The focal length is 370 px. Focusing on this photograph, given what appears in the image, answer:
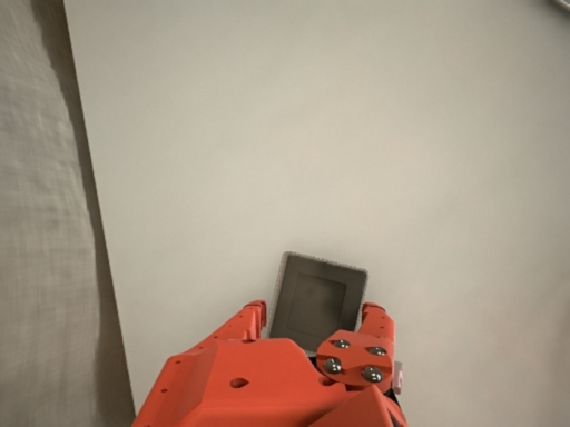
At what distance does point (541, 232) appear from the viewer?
0.209m

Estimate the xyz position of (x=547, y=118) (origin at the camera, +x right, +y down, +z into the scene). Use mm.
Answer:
(152, -55, 214)

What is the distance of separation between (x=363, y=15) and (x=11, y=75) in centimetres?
24.6

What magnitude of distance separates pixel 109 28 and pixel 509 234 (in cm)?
32.2

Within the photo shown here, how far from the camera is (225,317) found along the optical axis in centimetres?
24.6

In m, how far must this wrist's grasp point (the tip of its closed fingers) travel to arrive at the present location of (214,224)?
0.098

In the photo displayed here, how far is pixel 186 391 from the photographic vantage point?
9.4cm

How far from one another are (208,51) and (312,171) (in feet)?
0.395

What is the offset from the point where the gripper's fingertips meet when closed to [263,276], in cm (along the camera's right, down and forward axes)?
(-1.9, -0.4, 6.1)

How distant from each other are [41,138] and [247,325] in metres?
0.218

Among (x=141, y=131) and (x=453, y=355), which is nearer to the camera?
(x=453, y=355)

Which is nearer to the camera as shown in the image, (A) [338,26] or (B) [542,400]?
(B) [542,400]

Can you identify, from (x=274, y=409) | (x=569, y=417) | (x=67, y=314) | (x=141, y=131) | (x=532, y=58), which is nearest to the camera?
(x=274, y=409)

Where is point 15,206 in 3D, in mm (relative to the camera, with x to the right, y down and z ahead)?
(-165, -4, 225)

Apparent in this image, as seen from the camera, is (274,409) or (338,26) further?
(338,26)

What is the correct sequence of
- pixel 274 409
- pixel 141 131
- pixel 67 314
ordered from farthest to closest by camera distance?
pixel 141 131
pixel 67 314
pixel 274 409

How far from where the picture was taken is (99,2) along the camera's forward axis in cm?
29.7

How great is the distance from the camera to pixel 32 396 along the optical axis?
227mm

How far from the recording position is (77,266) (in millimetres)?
260

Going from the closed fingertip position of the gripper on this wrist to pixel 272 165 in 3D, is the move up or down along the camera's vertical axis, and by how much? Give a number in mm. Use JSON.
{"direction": "up", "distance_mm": 78}

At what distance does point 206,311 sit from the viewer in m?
0.249

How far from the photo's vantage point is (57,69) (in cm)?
31.9

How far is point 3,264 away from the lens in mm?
208

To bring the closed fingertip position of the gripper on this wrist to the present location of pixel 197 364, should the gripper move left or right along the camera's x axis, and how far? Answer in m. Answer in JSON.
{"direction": "left", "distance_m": 0.029}

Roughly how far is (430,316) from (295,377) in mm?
155

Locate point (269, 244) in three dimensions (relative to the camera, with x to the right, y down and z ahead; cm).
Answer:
(-1.0, 2.0, 24.4)

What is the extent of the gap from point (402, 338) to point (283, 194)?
116 millimetres
